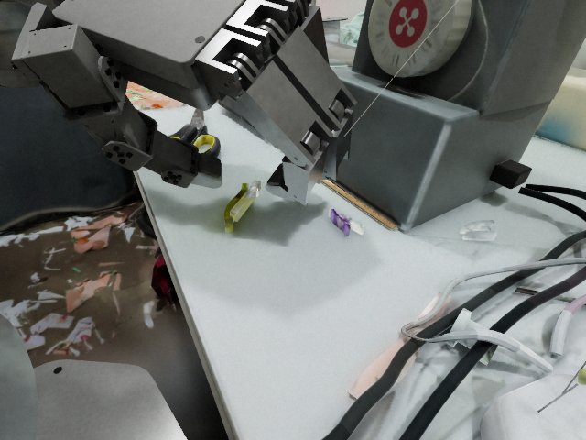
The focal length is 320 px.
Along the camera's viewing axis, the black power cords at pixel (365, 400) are 0.136 m out.
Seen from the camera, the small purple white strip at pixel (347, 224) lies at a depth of 0.254 m.
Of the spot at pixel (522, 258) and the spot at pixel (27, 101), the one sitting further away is the spot at pixel (27, 101).
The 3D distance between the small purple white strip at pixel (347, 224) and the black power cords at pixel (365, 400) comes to 0.139 m.
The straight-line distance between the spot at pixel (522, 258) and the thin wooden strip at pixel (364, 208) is 0.125 m.
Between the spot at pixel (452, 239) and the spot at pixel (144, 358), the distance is 1.015 m.
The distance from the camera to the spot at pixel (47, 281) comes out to 1.216 m.
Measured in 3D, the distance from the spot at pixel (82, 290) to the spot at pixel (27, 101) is 0.749 m.
